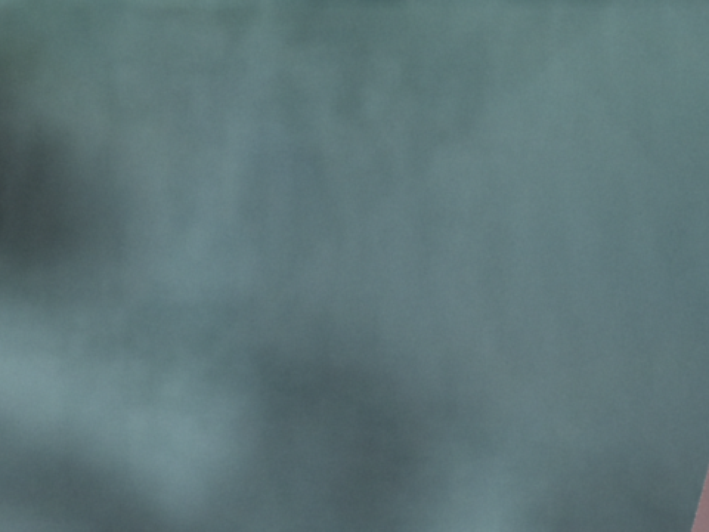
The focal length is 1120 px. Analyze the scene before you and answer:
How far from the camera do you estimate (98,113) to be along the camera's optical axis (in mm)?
827

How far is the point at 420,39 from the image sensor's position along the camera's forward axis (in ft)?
2.783

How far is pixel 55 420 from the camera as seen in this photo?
30.31 inches

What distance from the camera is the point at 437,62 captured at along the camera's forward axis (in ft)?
2.768

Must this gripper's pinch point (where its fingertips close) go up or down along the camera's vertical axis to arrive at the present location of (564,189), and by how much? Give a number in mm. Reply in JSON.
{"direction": "up", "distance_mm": 80}

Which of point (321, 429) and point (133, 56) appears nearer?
point (321, 429)

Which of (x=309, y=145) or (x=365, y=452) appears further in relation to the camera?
(x=309, y=145)

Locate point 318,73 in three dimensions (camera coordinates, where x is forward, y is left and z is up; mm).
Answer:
(839, 27, 145)

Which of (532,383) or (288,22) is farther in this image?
(288,22)

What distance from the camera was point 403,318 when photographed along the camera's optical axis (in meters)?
0.794

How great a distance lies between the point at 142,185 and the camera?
814 mm

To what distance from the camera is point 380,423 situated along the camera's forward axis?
775 mm

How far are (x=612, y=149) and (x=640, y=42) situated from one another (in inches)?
3.56

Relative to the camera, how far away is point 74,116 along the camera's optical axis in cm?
82.6

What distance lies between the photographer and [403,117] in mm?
832

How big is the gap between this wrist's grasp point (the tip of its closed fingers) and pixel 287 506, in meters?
0.647

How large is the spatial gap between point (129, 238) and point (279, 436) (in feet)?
0.591

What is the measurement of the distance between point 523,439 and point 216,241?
258 millimetres

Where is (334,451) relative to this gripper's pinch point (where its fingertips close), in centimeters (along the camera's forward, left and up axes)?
(64.1, 0.7, -10.3)

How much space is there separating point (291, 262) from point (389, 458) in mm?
155

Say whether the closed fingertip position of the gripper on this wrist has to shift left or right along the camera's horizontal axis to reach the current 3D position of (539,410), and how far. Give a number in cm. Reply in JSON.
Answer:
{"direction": "right", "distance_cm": 13.5}

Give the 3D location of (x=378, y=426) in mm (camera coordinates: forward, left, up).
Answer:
(775, -17, -111)

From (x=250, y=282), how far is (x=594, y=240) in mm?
250

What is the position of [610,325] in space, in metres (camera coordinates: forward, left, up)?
(0.797, -0.181, -0.042)

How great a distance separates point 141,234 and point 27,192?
0.297 ft
